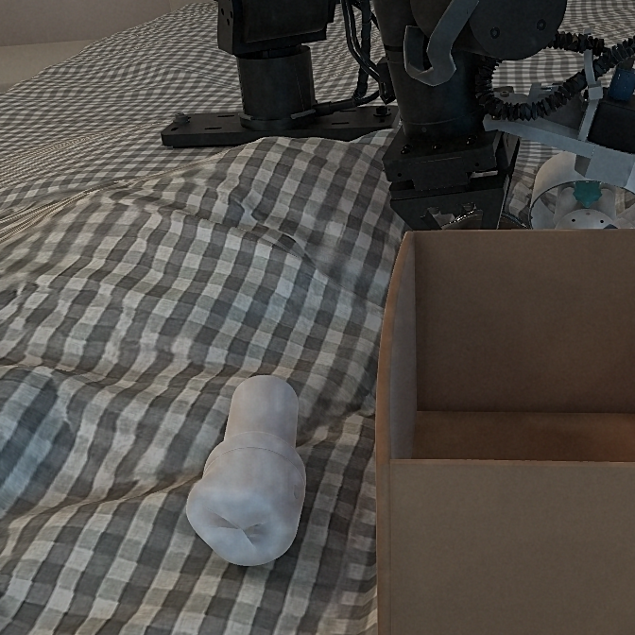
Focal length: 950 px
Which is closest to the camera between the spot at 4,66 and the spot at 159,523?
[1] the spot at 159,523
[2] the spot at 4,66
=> 1
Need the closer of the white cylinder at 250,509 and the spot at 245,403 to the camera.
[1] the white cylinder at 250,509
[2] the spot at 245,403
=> 1
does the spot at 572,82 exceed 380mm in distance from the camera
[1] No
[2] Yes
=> 2
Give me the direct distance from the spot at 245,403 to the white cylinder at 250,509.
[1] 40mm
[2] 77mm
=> 2
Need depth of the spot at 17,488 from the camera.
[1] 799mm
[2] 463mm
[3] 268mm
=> 2
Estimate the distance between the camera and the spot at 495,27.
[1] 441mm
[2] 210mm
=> 1
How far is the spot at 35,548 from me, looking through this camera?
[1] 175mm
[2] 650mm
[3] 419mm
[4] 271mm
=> 3
